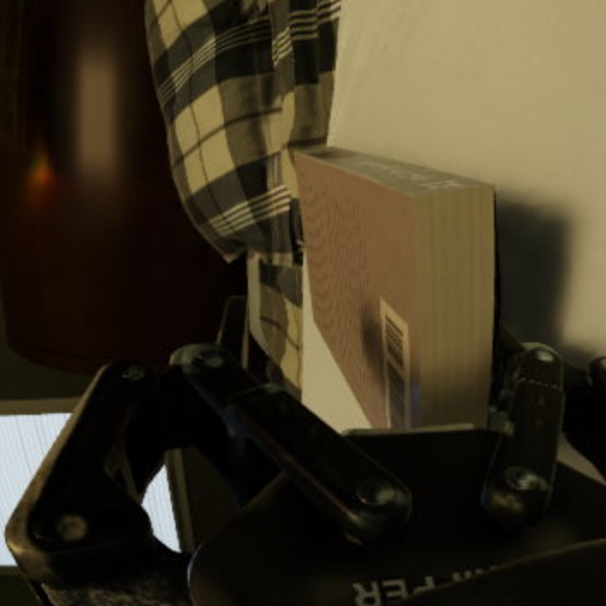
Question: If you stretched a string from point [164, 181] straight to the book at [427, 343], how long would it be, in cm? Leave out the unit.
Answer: 119.5

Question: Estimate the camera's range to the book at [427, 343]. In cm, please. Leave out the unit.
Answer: 12.9

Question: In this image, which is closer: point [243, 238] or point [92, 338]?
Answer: point [243, 238]

